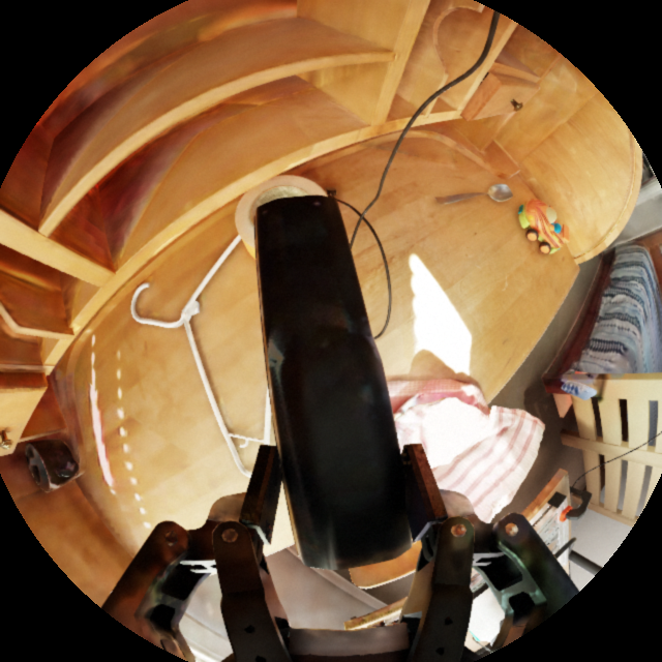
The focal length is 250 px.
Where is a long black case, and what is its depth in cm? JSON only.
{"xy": [352, 403], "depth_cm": 9.0}
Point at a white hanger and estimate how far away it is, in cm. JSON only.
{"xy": [194, 305], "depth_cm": 29.1}
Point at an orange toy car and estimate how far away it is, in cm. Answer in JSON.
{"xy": [542, 216], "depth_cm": 31.2}
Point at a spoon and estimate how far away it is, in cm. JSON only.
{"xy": [504, 192], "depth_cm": 36.2}
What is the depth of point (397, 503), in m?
0.079
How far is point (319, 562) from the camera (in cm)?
7.1
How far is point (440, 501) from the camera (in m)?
0.064
